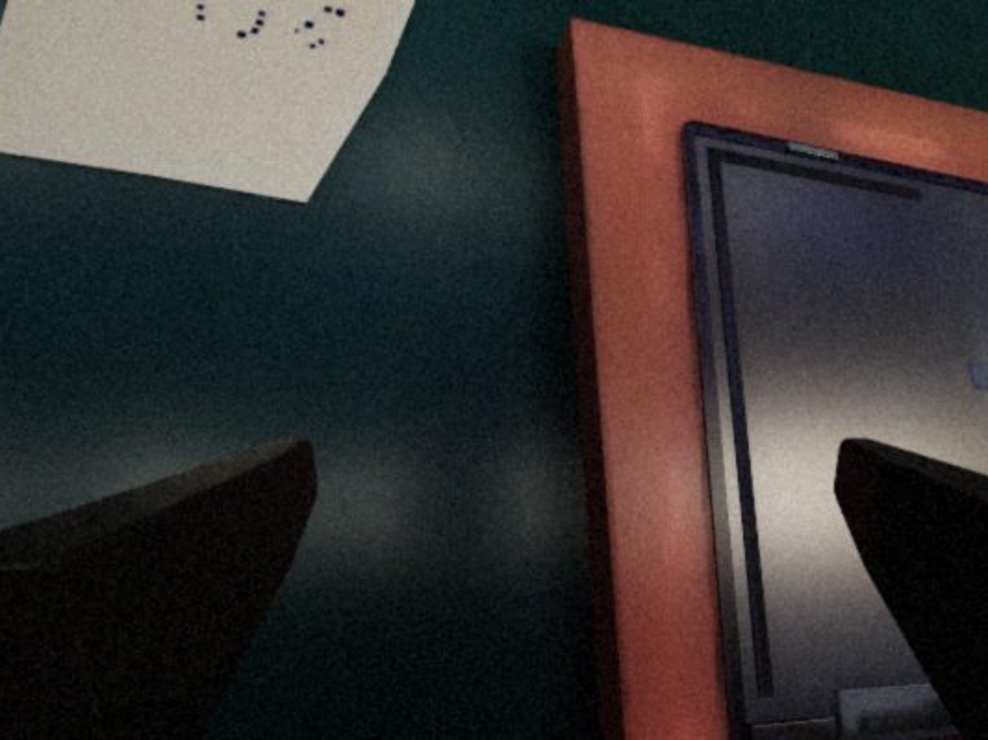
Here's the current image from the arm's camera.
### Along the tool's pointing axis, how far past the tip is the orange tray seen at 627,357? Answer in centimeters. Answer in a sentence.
Counting only the direction the gripper points, the orange tray seen at 627,357 is ahead of the jaw tips by 11.9 cm.

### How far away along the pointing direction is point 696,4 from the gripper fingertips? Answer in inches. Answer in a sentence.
The approach-axis offset between the TCP and point 696,4 is 10.0 in.

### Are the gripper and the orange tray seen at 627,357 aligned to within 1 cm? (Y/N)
N

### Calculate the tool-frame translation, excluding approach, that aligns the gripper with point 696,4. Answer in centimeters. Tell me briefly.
You'd move 6.1 cm right and 11.7 cm up.

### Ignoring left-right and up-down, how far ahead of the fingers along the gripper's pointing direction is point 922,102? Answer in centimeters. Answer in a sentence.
The along-axis distance from the fingertips to point 922,102 works out to 24.2 cm.

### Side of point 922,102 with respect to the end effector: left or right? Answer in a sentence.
Relative to the end effector, point 922,102 falls on the right.

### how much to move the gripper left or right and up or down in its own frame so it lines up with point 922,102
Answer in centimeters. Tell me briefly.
The gripper should go 16.8 cm right and 7.3 cm up.

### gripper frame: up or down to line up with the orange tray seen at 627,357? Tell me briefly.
Move down.

